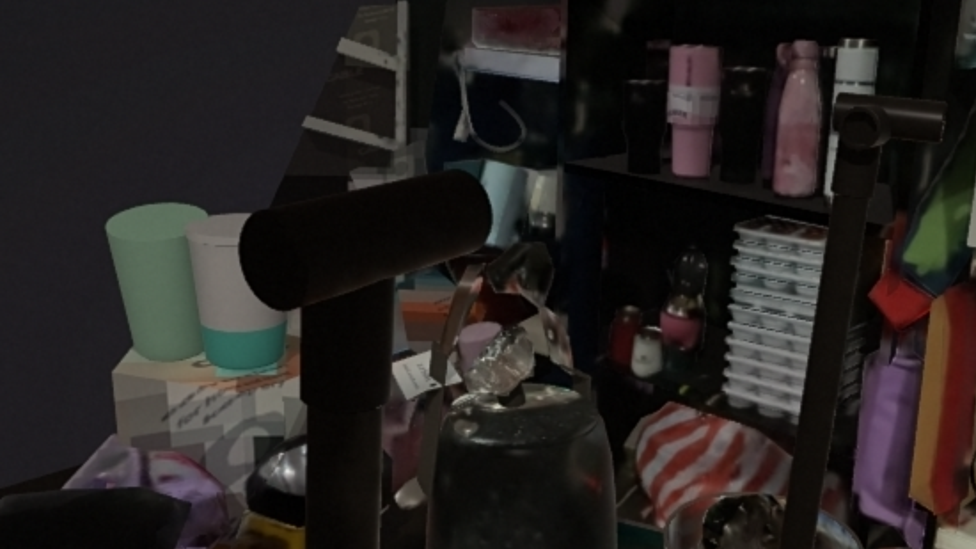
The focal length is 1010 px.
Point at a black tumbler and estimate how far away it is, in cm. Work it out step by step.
Position in the image: (732, 112)
Edge pixels: (738, 182), (744, 67)
Size in pixels = sqrt((744 - 738)**2 + (182 - 67)**2) = 115 px
Actual size ~ 20.7 cm
Distance = focal length * actual size / size in pixels = 1010 * 20.7 / 115 = 181.8 cm
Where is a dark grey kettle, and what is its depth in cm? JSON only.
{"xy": [485, 500], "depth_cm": 61.5}
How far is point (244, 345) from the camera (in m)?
0.93
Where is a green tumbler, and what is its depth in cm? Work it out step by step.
Position in the image: (164, 256)
Edge pixels: (157, 204), (157, 360)
Size in pixels = 360 - 204 = 156 px
Actual size ~ 15.0 cm
Distance = focal length * actual size / size in pixels = 1010 * 15.0 / 156 = 97.1 cm
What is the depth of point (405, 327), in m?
2.08
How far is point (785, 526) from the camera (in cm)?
40.1
